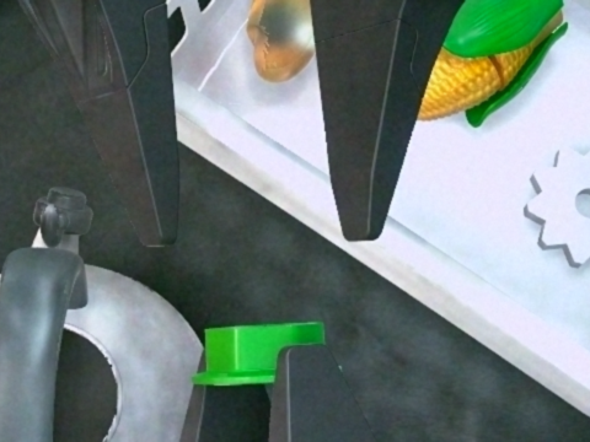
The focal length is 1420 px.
point (377, 324) observed depth - 59.3 cm
point (541, 394) vs point (352, 1) farther - Point (541, 394)
point (504, 114) depth from viewpoint - 61.4 cm
point (411, 356) distance from lens - 59.0 cm
point (339, 252) camera range - 60.0 cm
point (262, 77) z distance from camera - 59.7 cm
point (541, 394) distance from point (352, 1) - 28.9 cm
